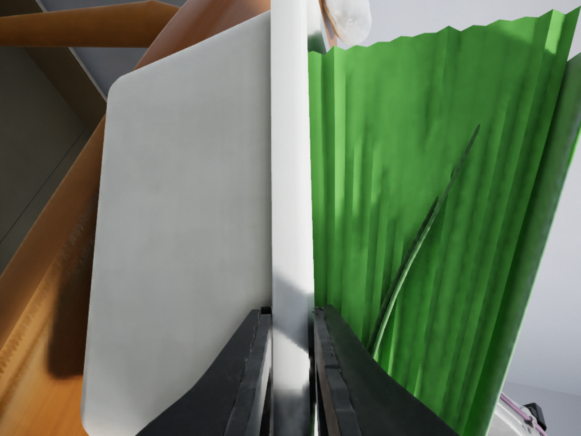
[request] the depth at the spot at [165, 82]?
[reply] The camera is 134 millimeters from the spot at [165, 82].
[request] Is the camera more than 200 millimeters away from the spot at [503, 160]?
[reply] No
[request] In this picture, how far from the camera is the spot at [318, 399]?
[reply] 86 millimeters from the camera.
